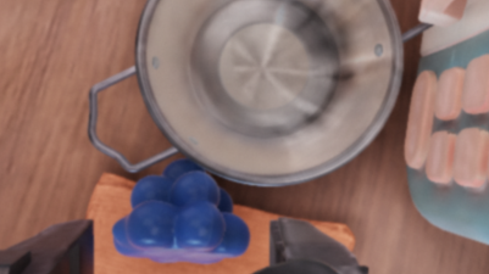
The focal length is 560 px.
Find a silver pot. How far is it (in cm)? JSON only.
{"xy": [281, 73], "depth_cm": 23.3}
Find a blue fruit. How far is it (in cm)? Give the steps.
Pixel: (174, 200)
Edge pixels: (180, 261), (183, 158)
Span in the image = √((183 - 180)² + (261 - 158)²) = 103 px
True span ≈ 3.7 cm
Depth = focal length × true span / span in the image = 560 × 3.7 / 103 = 20.1 cm
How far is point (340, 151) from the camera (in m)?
0.203
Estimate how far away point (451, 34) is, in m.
0.199
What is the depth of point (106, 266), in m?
0.219
